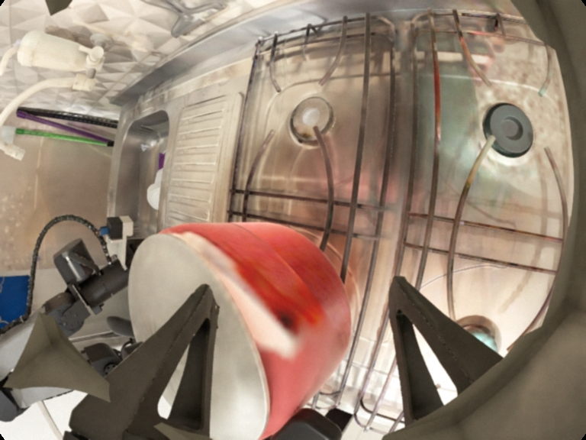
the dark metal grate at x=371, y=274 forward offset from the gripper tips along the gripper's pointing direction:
9 cm
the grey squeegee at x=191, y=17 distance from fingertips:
42 cm
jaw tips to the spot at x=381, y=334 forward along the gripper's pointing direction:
5 cm
